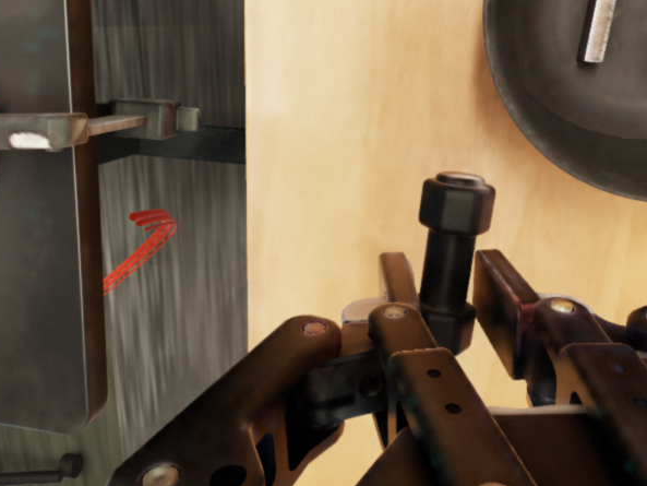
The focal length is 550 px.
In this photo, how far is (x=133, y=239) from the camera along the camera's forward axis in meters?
1.20

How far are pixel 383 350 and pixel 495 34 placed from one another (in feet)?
0.67

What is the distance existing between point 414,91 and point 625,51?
0.358ft

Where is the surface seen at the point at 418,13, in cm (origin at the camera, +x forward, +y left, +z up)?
(29.3, -5.2, 12.5)

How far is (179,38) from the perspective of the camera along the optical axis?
1.04m

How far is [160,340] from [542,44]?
1.14 metres

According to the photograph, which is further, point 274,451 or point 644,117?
point 644,117

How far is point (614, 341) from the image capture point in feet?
0.40

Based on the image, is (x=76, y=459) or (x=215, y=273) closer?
(x=215, y=273)

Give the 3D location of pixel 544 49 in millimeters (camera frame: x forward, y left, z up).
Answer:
(284, -116, 102)

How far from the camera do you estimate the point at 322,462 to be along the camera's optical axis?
1.287ft

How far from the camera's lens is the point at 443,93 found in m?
0.30

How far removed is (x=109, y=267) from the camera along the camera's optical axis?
1.23m

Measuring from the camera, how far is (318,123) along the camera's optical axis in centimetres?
32.0

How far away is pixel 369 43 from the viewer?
30.2cm

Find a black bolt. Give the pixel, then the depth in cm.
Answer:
(451, 240), 15.6 cm

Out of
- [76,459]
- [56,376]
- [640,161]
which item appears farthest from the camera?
[76,459]

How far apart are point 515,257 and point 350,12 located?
17.0 centimetres
